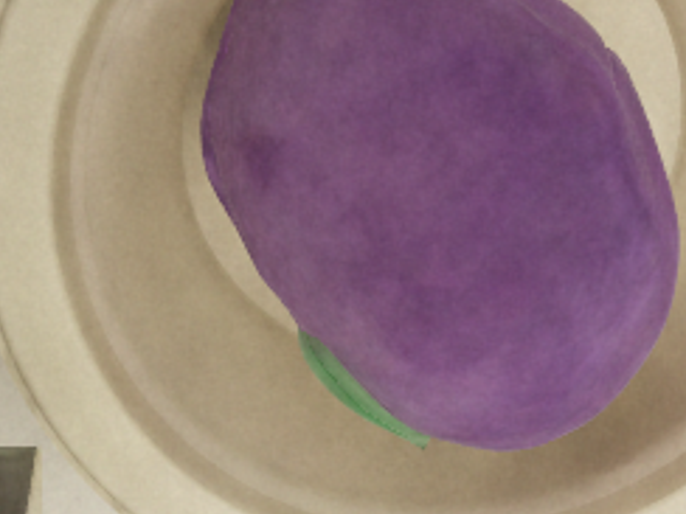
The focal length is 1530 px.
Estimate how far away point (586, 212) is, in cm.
21.5
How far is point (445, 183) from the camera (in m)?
0.210
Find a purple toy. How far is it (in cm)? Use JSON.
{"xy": [378, 139], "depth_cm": 21.2}
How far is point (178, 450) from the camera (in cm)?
25.8
